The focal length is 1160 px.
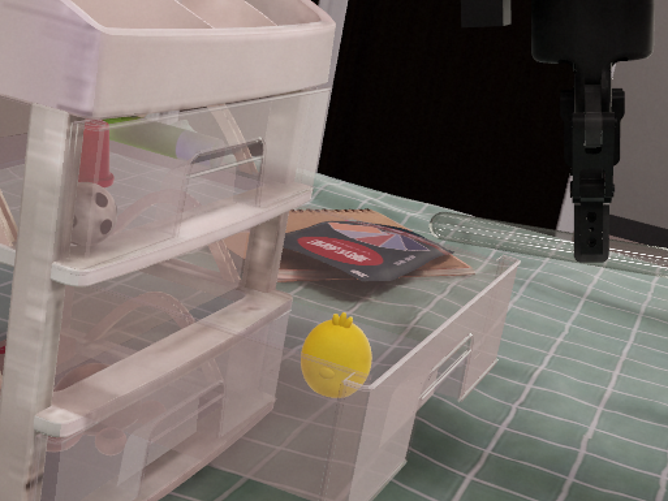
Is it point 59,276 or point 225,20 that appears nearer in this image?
point 59,276

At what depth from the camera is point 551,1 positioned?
27.52 inches

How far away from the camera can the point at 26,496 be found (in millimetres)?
455

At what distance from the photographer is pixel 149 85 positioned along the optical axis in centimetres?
43.3

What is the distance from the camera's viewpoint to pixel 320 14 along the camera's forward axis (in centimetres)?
59.4

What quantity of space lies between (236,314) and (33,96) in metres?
0.204

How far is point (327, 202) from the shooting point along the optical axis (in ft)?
3.751

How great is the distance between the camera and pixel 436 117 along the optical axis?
1930 millimetres

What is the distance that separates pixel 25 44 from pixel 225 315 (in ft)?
0.689

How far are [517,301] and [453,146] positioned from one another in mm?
1049

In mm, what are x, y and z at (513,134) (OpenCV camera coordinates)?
(308, -199, 1989)

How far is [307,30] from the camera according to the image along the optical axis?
0.548m

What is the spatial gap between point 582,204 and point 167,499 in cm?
33.2

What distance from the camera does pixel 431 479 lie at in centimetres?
60.1

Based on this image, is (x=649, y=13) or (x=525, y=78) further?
(x=525, y=78)

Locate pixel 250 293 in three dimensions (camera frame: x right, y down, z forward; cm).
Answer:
(-4.5, 2.3, 62.6)

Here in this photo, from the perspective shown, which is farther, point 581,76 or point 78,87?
point 581,76
